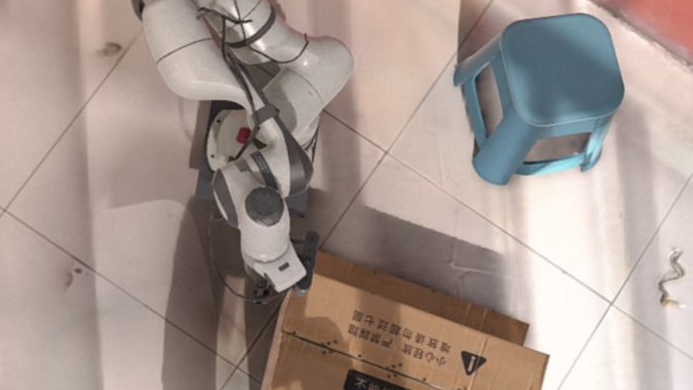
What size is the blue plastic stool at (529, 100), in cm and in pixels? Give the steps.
Physical span ≈ 35.5 cm
Edges: (469, 115), (622, 79)
Span in pixels = √((622 − 469)² + (115 − 79)²) = 157 px
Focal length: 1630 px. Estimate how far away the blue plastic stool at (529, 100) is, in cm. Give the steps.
Depth = focal length × physical span / span in pixels = 1630 × 35.5 / 157 = 368.6 cm
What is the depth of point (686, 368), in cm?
360.0
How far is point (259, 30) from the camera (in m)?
3.033
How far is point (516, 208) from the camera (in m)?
3.635
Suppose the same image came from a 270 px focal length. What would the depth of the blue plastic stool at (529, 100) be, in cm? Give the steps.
Depth = focal length × physical span / span in pixels = 270 × 35.5 / 157 = 61.1 cm
